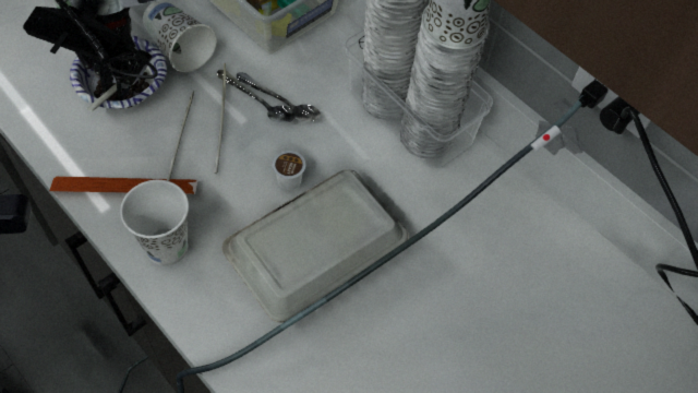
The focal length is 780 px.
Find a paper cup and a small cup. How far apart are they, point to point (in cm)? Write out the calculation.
Paper cup: at (156, 203), depth ≈ 109.2 cm
Small cup: at (290, 167), depth ≈ 116.2 cm
Offset across the image ≈ 19.1 cm
Depth offset = 116.2 - 109.2 = 7.0 cm
Straight-line distance = √(offset across the image² + depth offset²) = √(19.1² + 7.0²) = 20.3 cm
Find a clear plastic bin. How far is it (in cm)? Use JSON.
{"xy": [271, 30], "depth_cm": 126.4}
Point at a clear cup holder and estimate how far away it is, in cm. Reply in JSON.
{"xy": [431, 155], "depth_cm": 120.0}
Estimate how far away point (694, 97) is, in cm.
47.4
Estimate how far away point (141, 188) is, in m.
1.056
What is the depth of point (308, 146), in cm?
123.8
